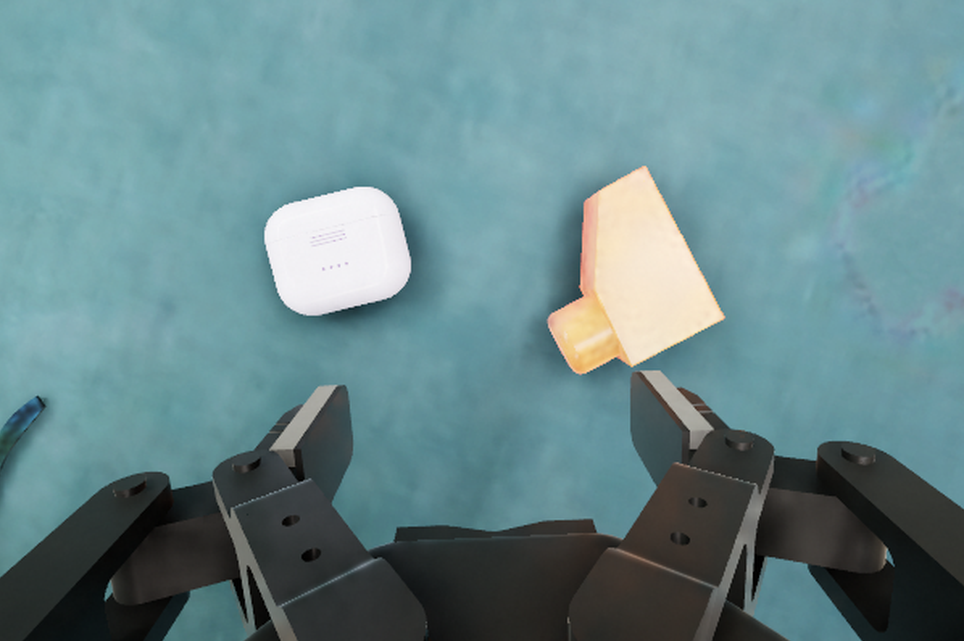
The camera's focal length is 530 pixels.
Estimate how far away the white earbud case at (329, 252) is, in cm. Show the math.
Actual span ≈ 5.2 cm
Edges: (272, 267), (404, 234)
Span in the image = sqrt((404 - 272)^2 + (267 - 234)^2) = 136 px
Distance = focal length * actual span / span in the image = 530 * 5.2 / 136 = 20.3 cm
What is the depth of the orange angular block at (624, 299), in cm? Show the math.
Actual span ≈ 6.0 cm
Edges: (583, 220), (653, 355)
Span in the image = sqrt((653 - 583)^2 + (355 - 220)^2) = 152 px
Distance = focal length * actual span / span in the image = 530 * 6.0 / 152 = 20.9 cm
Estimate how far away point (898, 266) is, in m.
0.220
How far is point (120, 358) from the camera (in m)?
0.227
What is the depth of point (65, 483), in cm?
22.9
